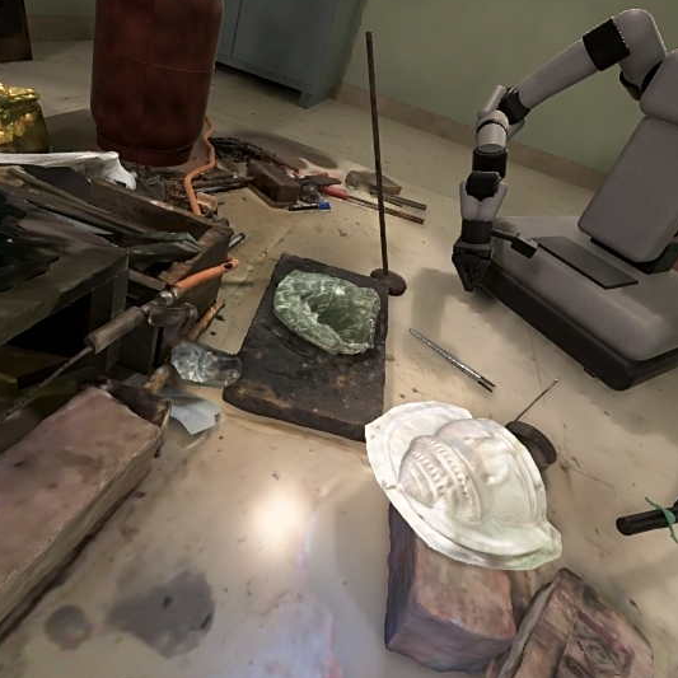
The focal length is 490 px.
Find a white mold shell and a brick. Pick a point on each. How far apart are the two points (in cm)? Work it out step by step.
White mold shell: pixel (461, 480), depth ~ 57.6 cm
Brick: pixel (466, 606), depth ~ 48.2 cm
Difference across the image ~ 8.6 cm
Depth difference = 57.6 - 48.2 = 9.4 cm
Total distance = sqrt(difference across the image**2 + depth difference**2) = sqrt(8.6**2 + 9.4**2) = 12.7 cm
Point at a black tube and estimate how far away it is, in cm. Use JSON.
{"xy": [649, 519], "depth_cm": 66.4}
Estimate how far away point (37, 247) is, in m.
0.51
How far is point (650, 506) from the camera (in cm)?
79.4
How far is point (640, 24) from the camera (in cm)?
97.1
